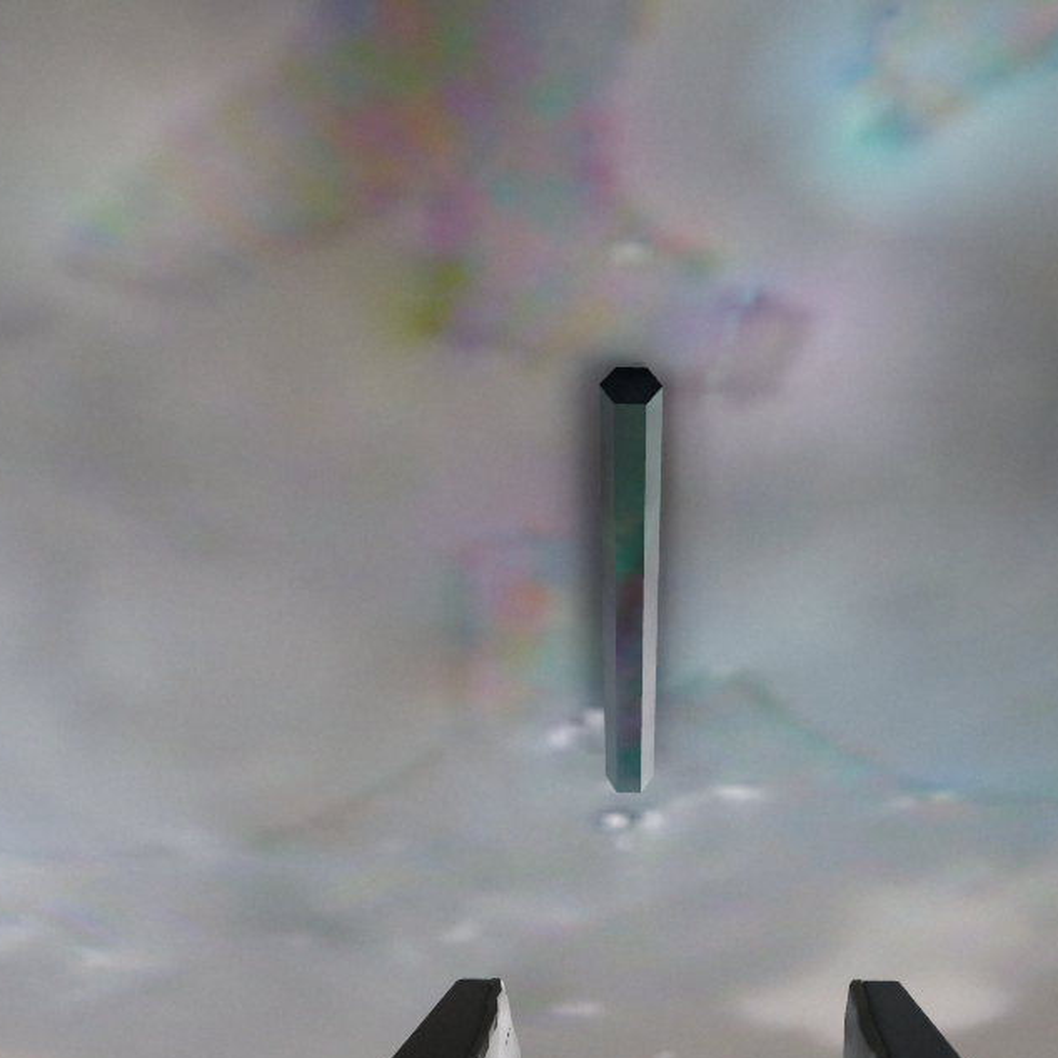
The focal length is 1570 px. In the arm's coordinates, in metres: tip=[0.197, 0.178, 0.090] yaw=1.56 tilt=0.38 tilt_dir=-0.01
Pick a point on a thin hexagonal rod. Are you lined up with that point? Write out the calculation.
Thin hexagonal rod: pixel (623, 708)
Going straight down, the gripper lands at: (684, 435)
Gap right in the picture ~ -0.009 m
Gap up in the picture ~ -0.050 m
Picture right, in the arm's axes = (cos(yaw), sin(yaw)) = (cos(1.56), sin(1.56)) = (0.011, 1.000)
Picture up, in the arm's axes = (-sin(yaw), cos(yaw)) = (-1.000, 0.011)
Move = gap right * picture right + gap up * picture up = -0.009 * (0.011, 1.000) + (-0.050) * (-1.000, 0.011) = (0.050, -0.010) m
Target = tip + move = (0.197, 0.178) + (0.050, -0.010) = (0.247, 0.168) m
Distance to move = sqrt(0.050**2 + (-0.010)**2) = 0.051 m
Lined up (within 0.02 m)? 0.051 >= 0.02, so no
